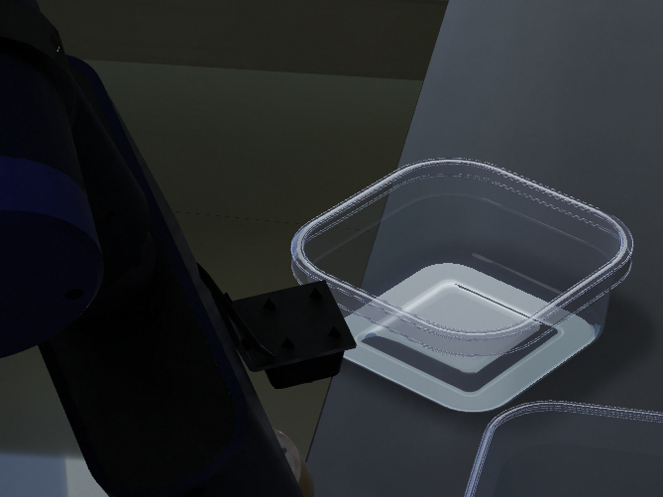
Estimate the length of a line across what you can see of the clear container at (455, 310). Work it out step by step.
Real size ~ 12.9 cm
Edges: (318, 215), (595, 341)
Apparent size = sqrt((595 - 318)**2 + (341 - 215)**2) = 304 px
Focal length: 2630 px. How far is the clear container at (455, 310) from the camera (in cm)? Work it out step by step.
Depth = focal length * real size / apparent size = 2630 * 12.9 / 304 = 111.6 cm
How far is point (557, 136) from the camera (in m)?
1.28
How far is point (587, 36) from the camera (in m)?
1.36
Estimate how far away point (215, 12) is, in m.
2.83
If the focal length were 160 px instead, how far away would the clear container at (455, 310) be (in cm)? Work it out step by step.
Depth = focal length * real size / apparent size = 160 * 12.9 / 304 = 6.8 cm
